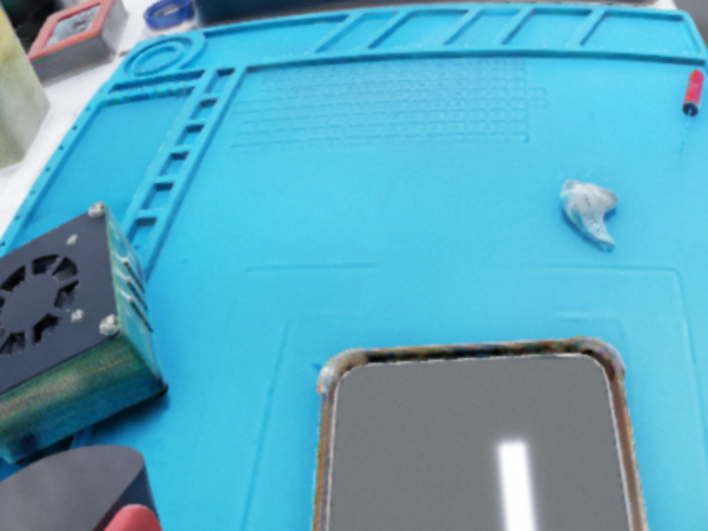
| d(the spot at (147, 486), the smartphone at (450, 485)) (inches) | 3 |
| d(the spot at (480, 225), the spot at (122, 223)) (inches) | 5 |
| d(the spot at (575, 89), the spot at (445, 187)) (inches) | 3 |
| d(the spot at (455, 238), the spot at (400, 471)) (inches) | 4 |
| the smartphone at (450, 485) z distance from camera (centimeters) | 15 |
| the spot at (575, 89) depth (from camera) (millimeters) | 264 |
